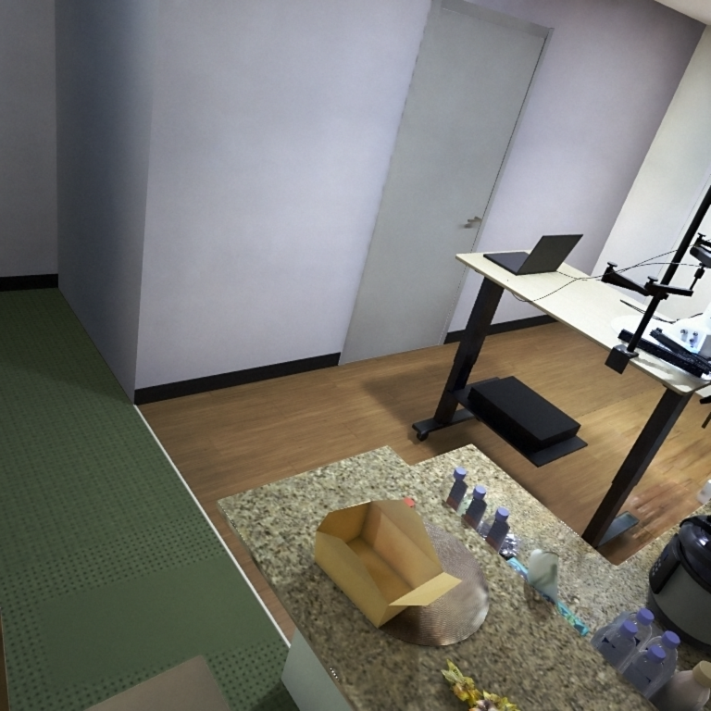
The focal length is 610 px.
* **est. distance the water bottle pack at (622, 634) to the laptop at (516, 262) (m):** 2.01
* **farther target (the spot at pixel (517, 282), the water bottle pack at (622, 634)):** spot at pixel (517, 282)
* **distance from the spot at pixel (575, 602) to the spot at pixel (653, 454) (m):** 1.23
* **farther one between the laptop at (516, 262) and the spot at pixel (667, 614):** laptop at (516, 262)
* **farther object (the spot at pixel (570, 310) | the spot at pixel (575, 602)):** spot at pixel (570, 310)
